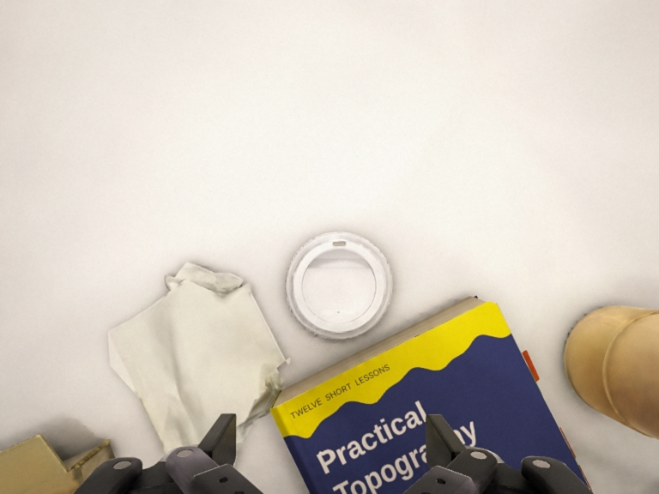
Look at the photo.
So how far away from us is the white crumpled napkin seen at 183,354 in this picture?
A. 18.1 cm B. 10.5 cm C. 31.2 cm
C. 31.2 cm

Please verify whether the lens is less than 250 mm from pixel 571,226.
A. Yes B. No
B. No

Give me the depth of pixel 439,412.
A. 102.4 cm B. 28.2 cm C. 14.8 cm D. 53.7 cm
B. 28.2 cm

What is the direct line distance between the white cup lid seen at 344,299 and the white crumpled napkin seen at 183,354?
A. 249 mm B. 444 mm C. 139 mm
C. 139 mm

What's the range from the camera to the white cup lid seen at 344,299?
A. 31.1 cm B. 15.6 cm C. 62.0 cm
A. 31.1 cm

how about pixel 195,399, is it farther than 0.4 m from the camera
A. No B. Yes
A. No

